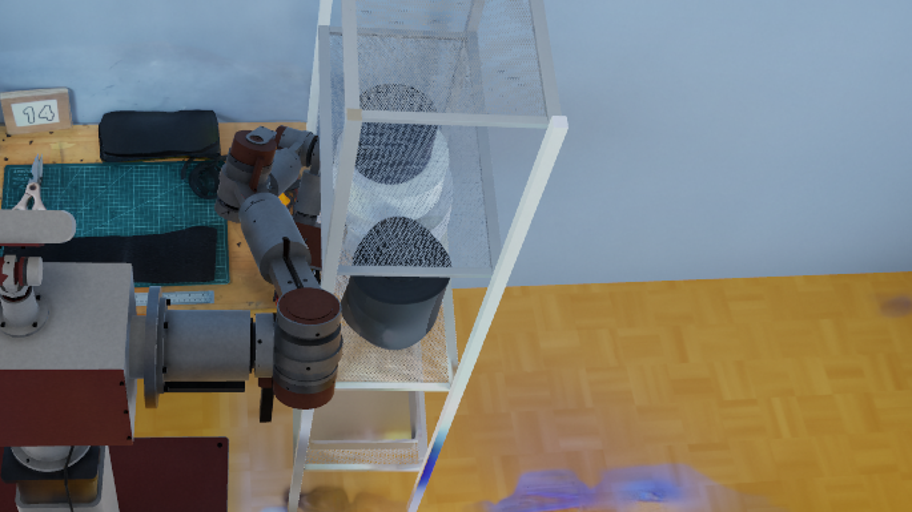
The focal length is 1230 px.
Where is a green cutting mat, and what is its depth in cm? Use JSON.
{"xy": [149, 209], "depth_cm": 254.1}
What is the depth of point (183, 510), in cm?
268.2
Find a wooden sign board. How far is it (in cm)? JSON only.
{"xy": [43, 108], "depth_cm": 255.9}
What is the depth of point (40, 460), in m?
1.963
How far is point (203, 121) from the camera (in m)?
2.639
